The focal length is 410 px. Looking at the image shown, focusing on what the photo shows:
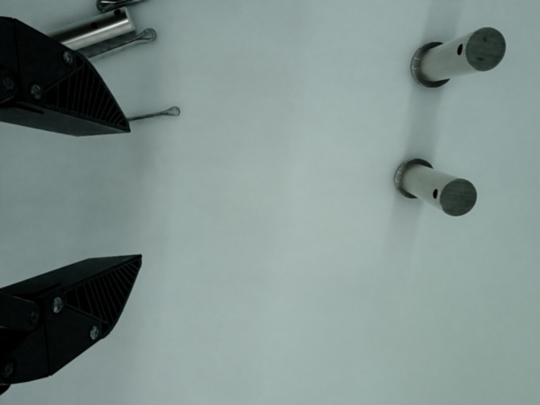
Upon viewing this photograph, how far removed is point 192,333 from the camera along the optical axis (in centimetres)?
29.3

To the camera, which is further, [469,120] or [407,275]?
[407,275]

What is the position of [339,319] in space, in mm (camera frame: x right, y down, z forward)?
(50, 83, 290)

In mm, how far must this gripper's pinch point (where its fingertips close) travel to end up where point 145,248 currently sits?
91

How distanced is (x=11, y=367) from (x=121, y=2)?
214 millimetres

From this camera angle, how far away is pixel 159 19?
24.9cm

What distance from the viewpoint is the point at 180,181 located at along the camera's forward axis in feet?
0.885

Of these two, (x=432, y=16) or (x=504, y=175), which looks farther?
(x=504, y=175)

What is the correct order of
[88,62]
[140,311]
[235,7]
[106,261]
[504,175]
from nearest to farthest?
1. [88,62]
2. [106,261]
3. [235,7]
4. [504,175]
5. [140,311]

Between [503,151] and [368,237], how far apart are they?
0.103m

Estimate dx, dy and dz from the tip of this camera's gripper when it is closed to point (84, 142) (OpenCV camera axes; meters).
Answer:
(-0.048, -0.041, 0.070)

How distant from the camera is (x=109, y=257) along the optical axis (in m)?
0.187

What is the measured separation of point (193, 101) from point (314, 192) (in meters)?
0.098

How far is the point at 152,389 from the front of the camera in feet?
0.993

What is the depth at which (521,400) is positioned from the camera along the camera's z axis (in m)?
0.304

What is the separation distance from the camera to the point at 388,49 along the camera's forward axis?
9.92 inches

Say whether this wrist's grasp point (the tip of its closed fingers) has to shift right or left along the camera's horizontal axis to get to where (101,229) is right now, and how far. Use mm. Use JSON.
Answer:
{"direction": "left", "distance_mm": 42}

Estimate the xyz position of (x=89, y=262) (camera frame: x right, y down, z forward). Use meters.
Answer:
(-0.079, 0.026, 0.177)

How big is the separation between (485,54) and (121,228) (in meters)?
0.237

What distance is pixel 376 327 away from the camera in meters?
0.291

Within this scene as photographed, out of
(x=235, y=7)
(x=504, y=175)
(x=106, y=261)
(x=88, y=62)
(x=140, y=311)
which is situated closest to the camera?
(x=88, y=62)

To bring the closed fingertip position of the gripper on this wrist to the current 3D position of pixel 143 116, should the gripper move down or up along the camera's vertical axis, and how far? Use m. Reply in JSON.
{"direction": "up", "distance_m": 0.057}

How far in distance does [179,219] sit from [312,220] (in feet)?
0.296

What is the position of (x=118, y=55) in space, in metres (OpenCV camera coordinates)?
(-0.094, -0.092, 0.253)

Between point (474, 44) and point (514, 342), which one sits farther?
point (514, 342)

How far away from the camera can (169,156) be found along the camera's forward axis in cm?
26.6

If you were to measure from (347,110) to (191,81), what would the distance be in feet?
0.330
